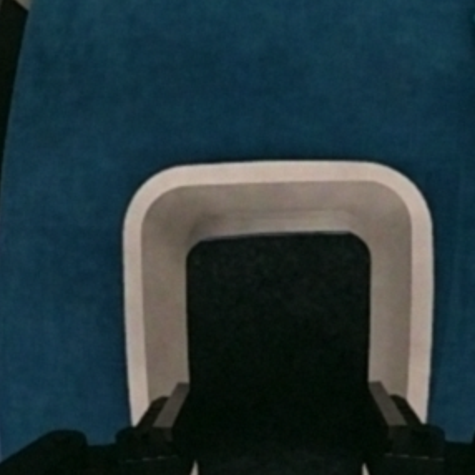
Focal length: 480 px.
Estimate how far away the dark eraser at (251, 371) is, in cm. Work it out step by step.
Real size ≈ 5.3 cm
Edge pixels: (188, 371), (368, 371)
Apparent size = 368 - 188 = 180 px
Distance from the camera = focal length * real size / apparent size = 480 * 5.3 / 180 = 14.1 cm
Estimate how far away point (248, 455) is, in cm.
13.9
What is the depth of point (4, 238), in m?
0.24
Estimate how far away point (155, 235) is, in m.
0.20
